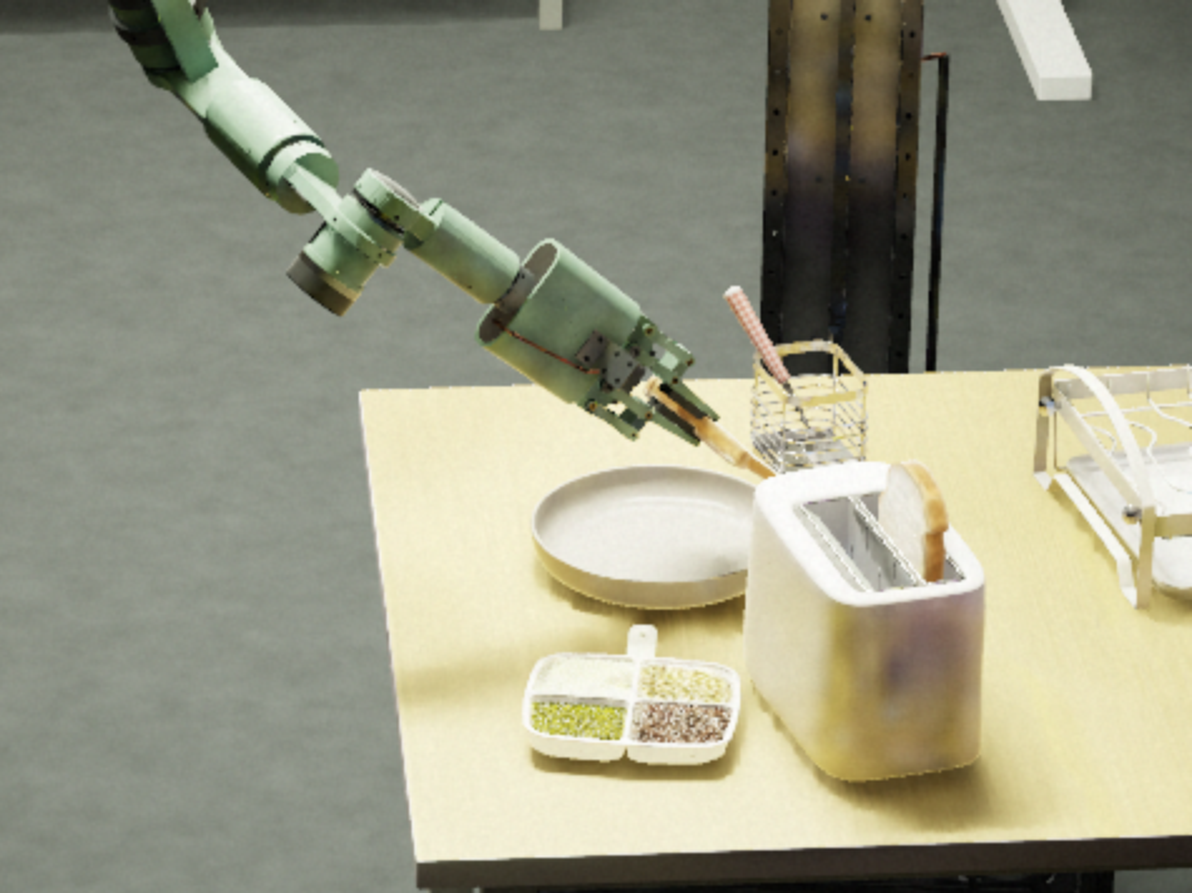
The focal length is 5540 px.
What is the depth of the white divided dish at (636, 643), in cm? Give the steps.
Actual size ≈ 16.7 cm
Opposite edges: (524, 693), (739, 693)
Apparent size = 739 - 524 = 215 px
Depth = focal length · actual size / apparent size = 5540 · 16.7 / 215 = 430.3 cm
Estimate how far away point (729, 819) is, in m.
4.150
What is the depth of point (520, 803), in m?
4.172
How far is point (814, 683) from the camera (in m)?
4.171
